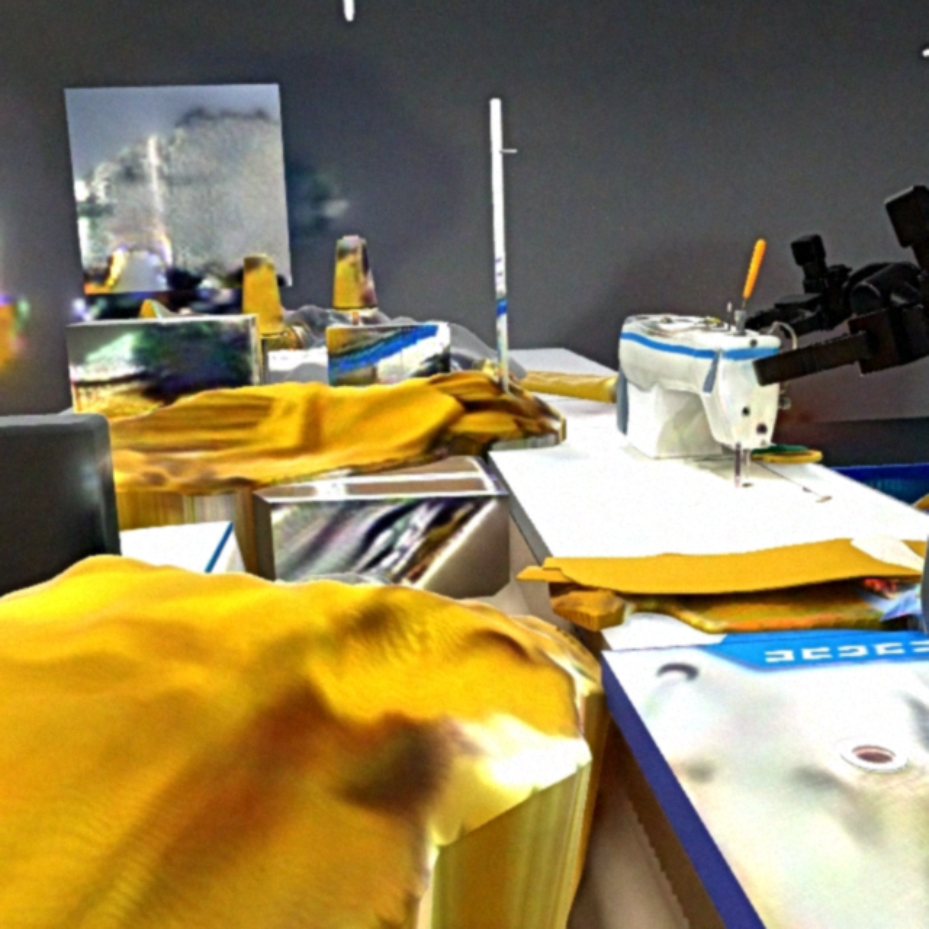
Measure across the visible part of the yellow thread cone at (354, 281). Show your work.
Real size ≈ 16.9 cm
Endpoints: (354, 235), (354, 309)
Size in the image = 309 - 235 = 74 px
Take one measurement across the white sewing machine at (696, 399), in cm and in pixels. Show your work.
Real size ≈ 23.7 cm
Endpoints: (684, 457), (713, 318)
Size in the image = √((713 - 684)² + (457 - 318)²) = 142 px
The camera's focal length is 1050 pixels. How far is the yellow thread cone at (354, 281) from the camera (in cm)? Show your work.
Distance = focal length · real size / size in the image = 1050 · 16.9 / 74 = 239.8 cm
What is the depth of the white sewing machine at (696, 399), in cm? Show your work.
Distance = focal length · real size / size in the image = 1050 · 23.7 / 142 = 175.2 cm
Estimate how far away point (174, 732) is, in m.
0.590
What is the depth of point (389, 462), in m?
1.763
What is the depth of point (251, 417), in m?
1.878
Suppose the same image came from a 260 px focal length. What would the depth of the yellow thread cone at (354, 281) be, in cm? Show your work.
Distance = focal length · real size / size in the image = 260 · 16.9 / 74 = 59.4 cm
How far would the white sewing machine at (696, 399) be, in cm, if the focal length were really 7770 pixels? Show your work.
Distance = focal length · real size / size in the image = 7770 · 23.7 / 142 = 1296.8 cm
